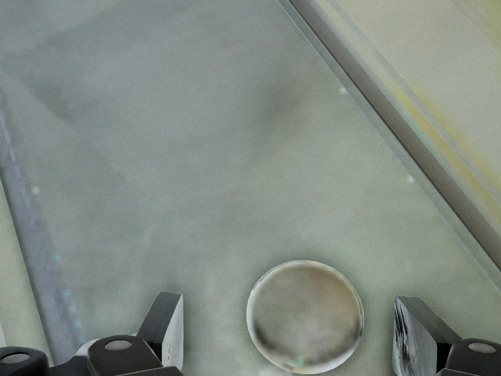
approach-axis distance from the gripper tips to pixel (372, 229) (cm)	2.6
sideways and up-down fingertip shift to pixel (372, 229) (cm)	3.0 to the right, 2.2 up
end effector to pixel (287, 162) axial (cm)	4.3
